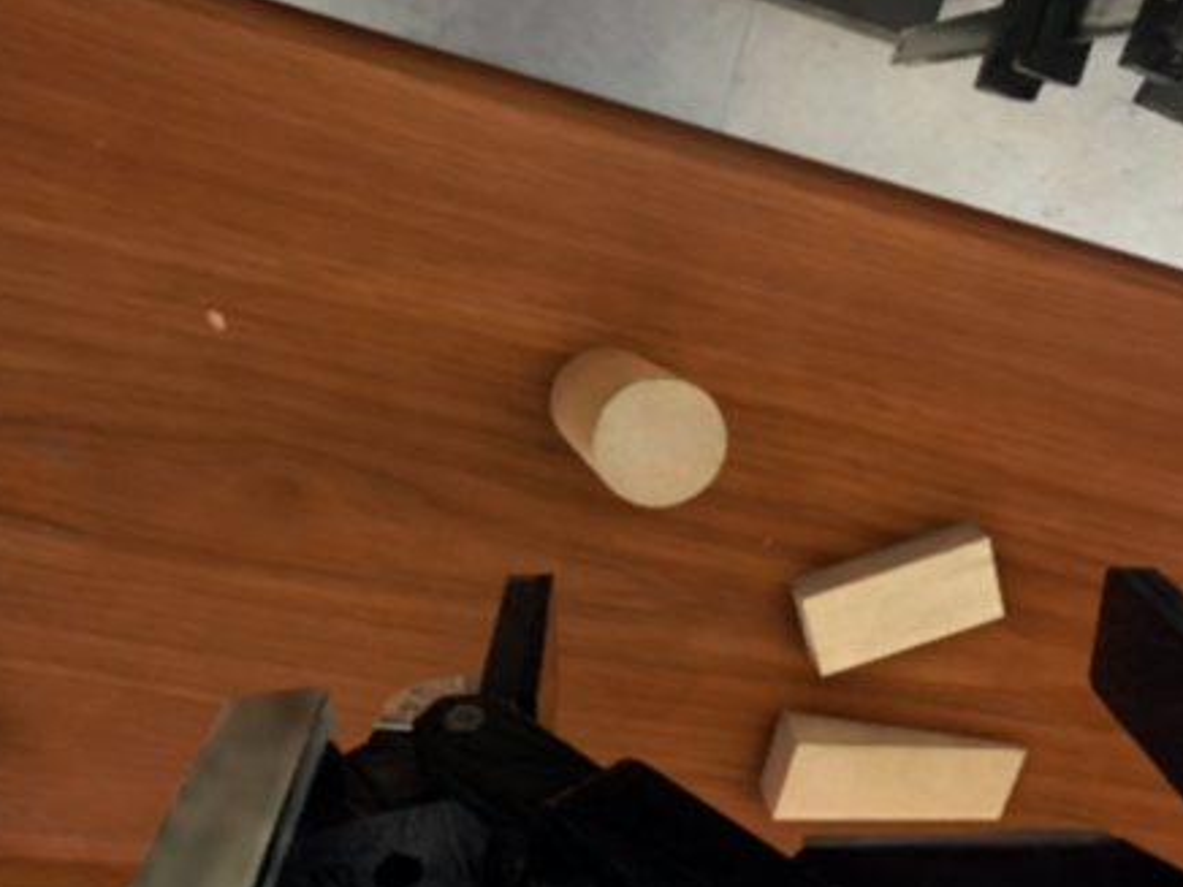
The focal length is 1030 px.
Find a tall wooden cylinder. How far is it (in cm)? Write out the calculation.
Pixel: (644, 410)
Endpoints: (608, 482), (664, 369)
Apparent size = sqrt((664 - 608)^2 + (482 - 369)^2) = 126 px
Real size ≈ 2.9 cm
Depth = focal length * real size / apparent size = 1030 * 2.9 / 126 = 23.7 cm
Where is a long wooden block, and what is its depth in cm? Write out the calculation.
Pixel: (907, 782)
Endpoints: (885, 818), (898, 726)
Apparent size = sqrt((898 - 885)^2 + (818 - 726)^2) = 93 px
Real size ≈ 3.1 cm
Depth = focal length * real size / apparent size = 1030 * 3.1 / 93 = 34.3 cm
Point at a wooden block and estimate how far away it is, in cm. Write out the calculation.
Pixel: (866, 614)
Endpoints: (803, 629), (995, 565)
Apparent size = sqrt((995 - 803)^2 + (629 - 565)^2) = 202 px
Real size ≈ 6.2 cm
Depth = focal length * real size / apparent size = 1030 * 6.2 / 202 = 31.6 cm
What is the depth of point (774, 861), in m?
0.084
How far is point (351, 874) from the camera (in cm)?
10.7
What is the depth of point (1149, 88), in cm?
31.4
